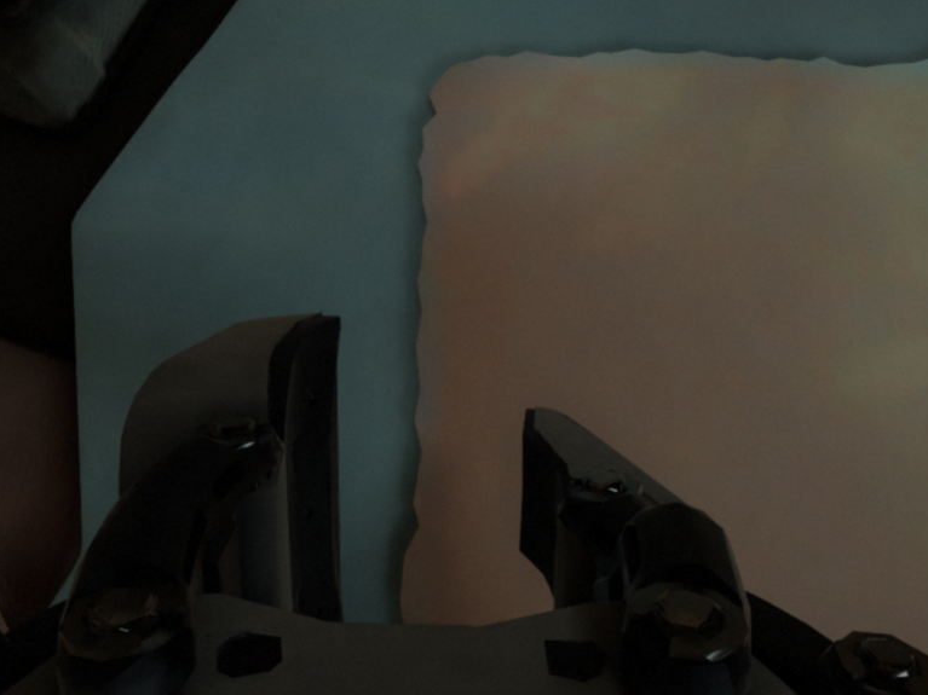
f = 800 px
**In the end effector's frame, what displacement reaches the surface at 246,108? I need it in inches. Return JSON. Use signs: + is right and up and forward.**
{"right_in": -2.2, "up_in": 2.2, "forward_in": 3.8}

